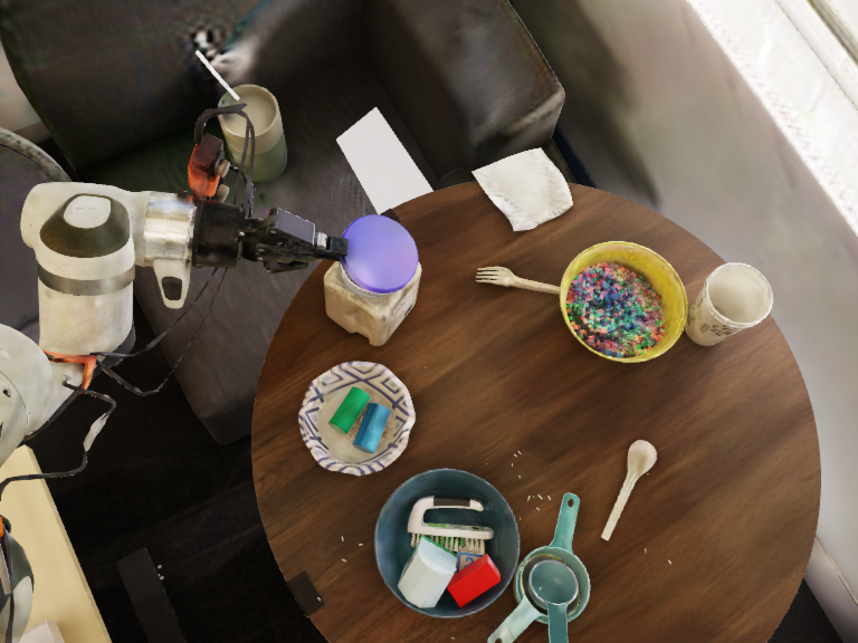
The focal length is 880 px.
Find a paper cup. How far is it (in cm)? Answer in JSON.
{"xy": [737, 300], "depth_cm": 121.4}
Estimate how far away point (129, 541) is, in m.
2.12
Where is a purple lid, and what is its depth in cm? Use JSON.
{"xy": [375, 269], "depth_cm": 106.1}
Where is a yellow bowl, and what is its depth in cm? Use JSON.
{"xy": [650, 270], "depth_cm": 123.6}
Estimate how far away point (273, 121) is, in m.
1.89
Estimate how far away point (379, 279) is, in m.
1.06
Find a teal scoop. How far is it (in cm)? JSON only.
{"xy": [553, 575], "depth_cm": 110.4}
